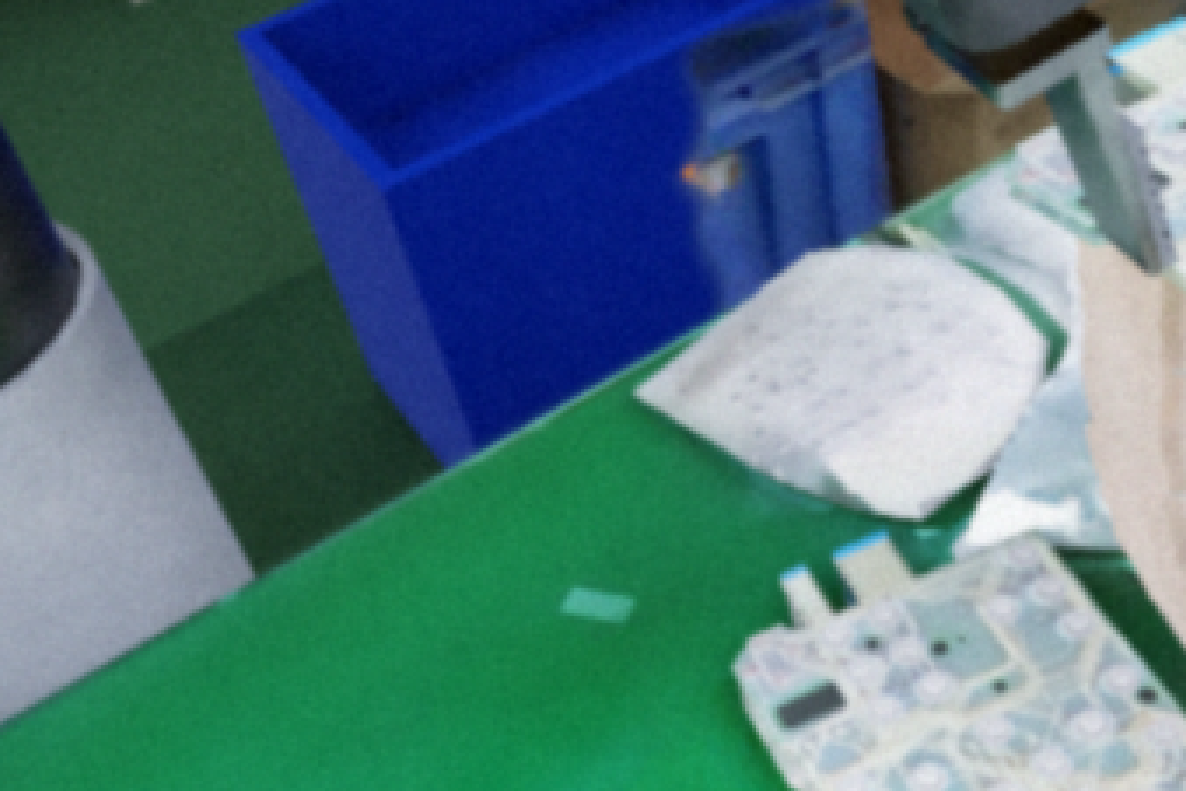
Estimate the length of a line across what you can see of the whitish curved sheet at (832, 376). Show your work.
True size ≈ 7.0 cm
Edges: (745, 386), (908, 369)
Size in the image = √((908 - 745)² + (386 - 369)²) = 164 px
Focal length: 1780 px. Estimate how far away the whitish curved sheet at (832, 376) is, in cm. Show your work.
Distance = focal length · true size / size in the image = 1780 · 7.0 / 164 = 76.0 cm
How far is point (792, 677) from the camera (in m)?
0.639
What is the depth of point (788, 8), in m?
1.649
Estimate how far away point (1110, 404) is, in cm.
55.1
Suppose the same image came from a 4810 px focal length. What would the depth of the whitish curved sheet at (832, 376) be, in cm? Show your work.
Distance = focal length · true size / size in the image = 4810 · 7.0 / 164 = 205.3 cm
